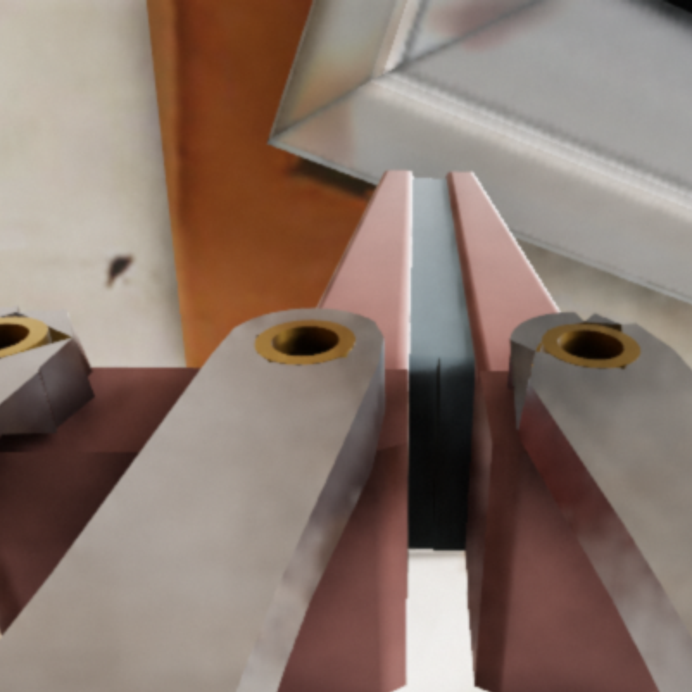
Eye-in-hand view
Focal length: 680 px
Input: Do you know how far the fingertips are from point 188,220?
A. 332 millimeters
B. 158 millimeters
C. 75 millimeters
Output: C. 75 millimeters
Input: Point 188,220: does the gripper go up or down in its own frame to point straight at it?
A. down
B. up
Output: A. down
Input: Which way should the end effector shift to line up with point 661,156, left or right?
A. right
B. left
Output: A. right
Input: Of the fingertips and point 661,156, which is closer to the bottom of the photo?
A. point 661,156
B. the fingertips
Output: B. the fingertips
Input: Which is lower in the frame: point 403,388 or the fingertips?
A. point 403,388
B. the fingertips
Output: A. point 403,388
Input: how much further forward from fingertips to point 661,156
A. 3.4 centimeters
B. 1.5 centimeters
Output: A. 3.4 centimeters
